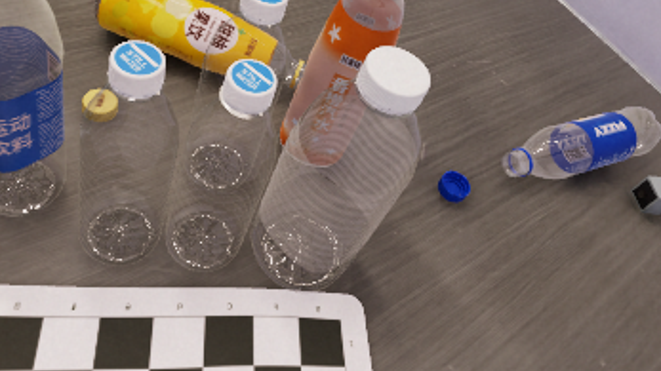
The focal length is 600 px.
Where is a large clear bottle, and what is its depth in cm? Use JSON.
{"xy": [343, 193], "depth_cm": 37.8}
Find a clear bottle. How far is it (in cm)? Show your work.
Position in the image: (124, 223)
Endpoints: (78, 169), (174, 169)
Span in the image = 174 - 78 = 96 px
True span ≈ 5.9 cm
Depth = focal length × true span / span in the image = 600 × 5.9 / 96 = 36.9 cm
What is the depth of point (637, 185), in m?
0.686
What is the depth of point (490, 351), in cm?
50.9
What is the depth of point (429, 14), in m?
0.802
